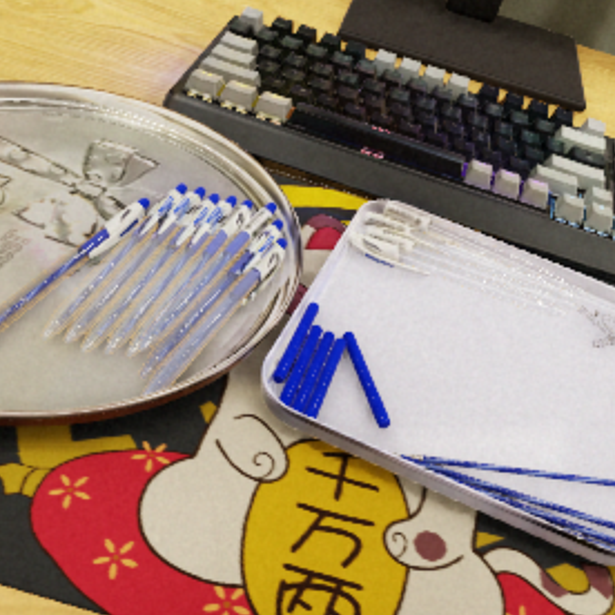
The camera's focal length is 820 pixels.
Question: From where this photo was taken, how far away is the white rectangular tray at (518,359)? A rough figure will do.
Answer: roughly 43 centimeters

Question: How much extra distance from the camera does the spot at pixel (355,50) have compared with the spot at pixel (67,524)? A rough figure will do.
Answer: roughly 27 centimeters

Question: What distance separates the pen at (172,223) from the camera? A rough figure will do.
Answer: roughly 43 centimeters

Question: The spot at pixel (375,444) to the spot at pixel (460,110), how far? A rough figure will do.
Answer: roughly 28 centimeters

Question: Please report the distance between the lens and the spot at pixel (502,466). A rough figure will do.
Answer: roughly 37 centimeters

Question: What distance separates the spot at pixel (375,444) from the camera? A rough figure will do.
Answer: roughly 37 centimeters

Question: What is the distance between the camera and the spot at pixel (54,27)? A rough figure will do.
Answer: roughly 59 centimeters

